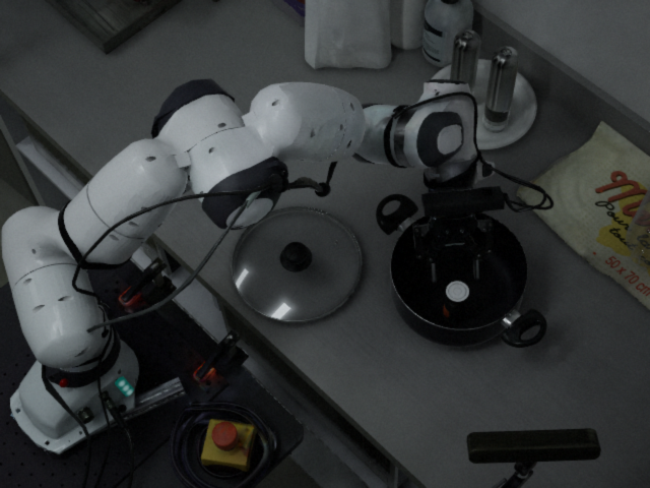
<question>Tell me: the stop button seen at x=222, y=438 or the glass lid seen at x=296, y=271, which is nearer the camera?</question>
<answer>stop button</answer>
<question>From where this photo was taken, how far away is the spot at x=331, y=112 in meters? Number only.</question>
<answer>1.46</answer>
<question>Compute the depth of the spot at x=121, y=136 in camera coordinates. (in meters) Number only.</question>
<answer>2.19</answer>
<question>Let me know the depth of the spot at x=214, y=469. (in meters) Number only.</question>
<answer>1.79</answer>
<question>Where along the depth axis is the spot at x=256, y=194, counting from the camera in meters? Number only.</question>
<answer>1.38</answer>
<question>Tell me the distance between the camera and the spot at x=502, y=362. (in meters) Number only.</question>
<answer>1.92</answer>
<question>Measure the straight-line distance from the spot at x=409, y=4 to the stop button seen at x=222, y=438. (in meters) Number only.</question>
<answer>0.96</answer>
<question>how far is it the spot at x=256, y=194 to the glass lid seen at x=296, y=271
(in meters) Number only.</question>
<answer>0.62</answer>
